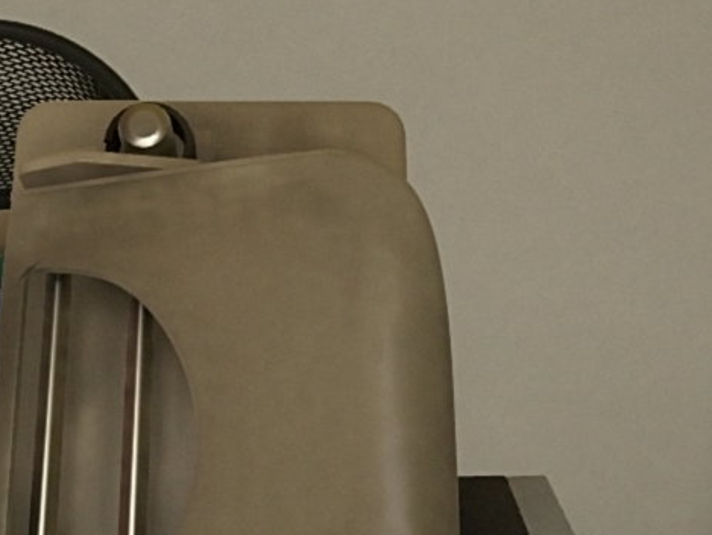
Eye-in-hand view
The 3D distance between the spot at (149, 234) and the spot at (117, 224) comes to 0.5 cm.
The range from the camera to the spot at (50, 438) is 13.1 cm.
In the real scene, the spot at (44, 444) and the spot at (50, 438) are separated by 0.1 cm, point to point.
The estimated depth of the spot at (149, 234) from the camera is 12.9 cm.
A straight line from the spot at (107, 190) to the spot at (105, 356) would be 2.4 cm long.
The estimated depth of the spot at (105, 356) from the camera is 14.6 cm.
